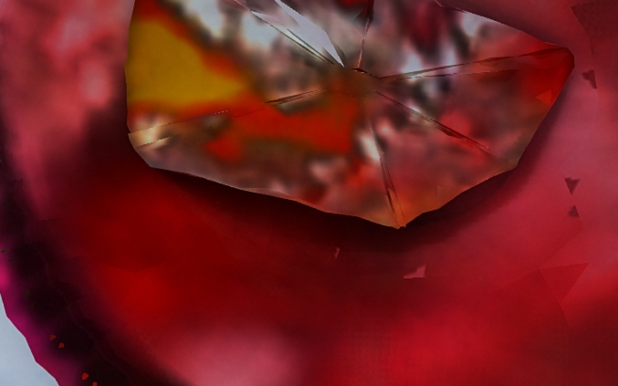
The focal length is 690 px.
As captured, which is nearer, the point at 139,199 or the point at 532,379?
the point at 532,379

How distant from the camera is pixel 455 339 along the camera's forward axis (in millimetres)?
127

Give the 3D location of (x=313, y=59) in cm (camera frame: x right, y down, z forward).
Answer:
(0.1, -2.7, 14.1)

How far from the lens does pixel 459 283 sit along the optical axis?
139 mm

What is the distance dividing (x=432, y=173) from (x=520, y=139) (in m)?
0.020

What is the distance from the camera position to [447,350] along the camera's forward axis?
0.125 m

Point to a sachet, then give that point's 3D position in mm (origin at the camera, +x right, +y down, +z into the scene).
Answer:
[283, 110], at (-5, -17, 140)

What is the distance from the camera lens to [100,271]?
12.0 centimetres

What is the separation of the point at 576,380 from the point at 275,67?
0.080 metres

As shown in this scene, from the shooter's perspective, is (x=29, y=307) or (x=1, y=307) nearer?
(x=29, y=307)

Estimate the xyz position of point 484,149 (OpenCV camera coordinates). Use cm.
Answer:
(3.6, -0.9, 14.2)

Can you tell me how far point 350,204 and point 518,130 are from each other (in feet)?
0.126

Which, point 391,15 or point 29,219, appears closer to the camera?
point 29,219

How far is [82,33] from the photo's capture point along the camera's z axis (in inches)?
5.19

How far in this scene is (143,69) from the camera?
0.455ft

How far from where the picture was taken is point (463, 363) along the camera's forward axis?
4.75 inches

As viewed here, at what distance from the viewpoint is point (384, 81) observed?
0.464 ft

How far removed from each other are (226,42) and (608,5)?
0.076 metres
